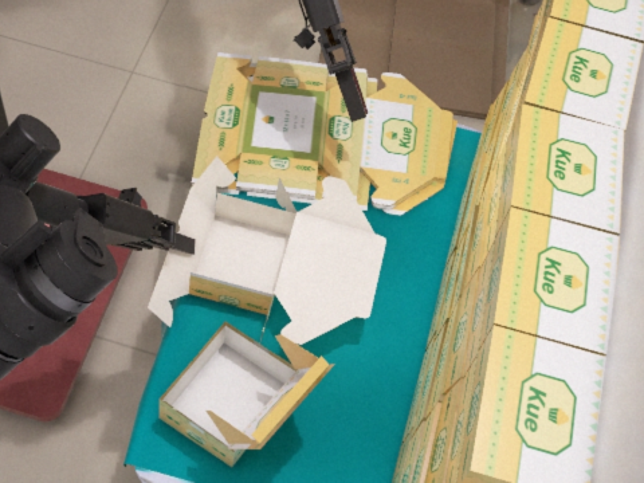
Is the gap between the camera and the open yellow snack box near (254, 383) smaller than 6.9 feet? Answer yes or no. Yes
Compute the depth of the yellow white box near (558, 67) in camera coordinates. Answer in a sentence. Relative to the camera, the yellow white box near (558, 67) sits at a depth of 3.9 feet.
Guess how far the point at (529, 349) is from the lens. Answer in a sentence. The picture puts the point at (529, 349) at a depth of 3.3 feet.
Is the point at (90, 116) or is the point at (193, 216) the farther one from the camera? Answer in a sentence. Comparing the point at (193, 216) and the point at (90, 116), the more distant object is the point at (90, 116).
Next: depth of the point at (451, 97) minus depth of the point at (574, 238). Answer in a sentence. The distance from the camera to the point at (451, 97) exceeds that to the point at (574, 238) by 3.4 feet.
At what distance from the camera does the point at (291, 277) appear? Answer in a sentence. The point at (291, 277) sits 4.6 feet from the camera.
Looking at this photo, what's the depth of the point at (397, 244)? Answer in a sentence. By my estimate, the point at (397, 244) is 5.0 feet from the camera.
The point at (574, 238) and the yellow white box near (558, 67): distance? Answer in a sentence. The yellow white box near (558, 67) lies at a distance from the point at (574, 238) of about 0.8 feet.
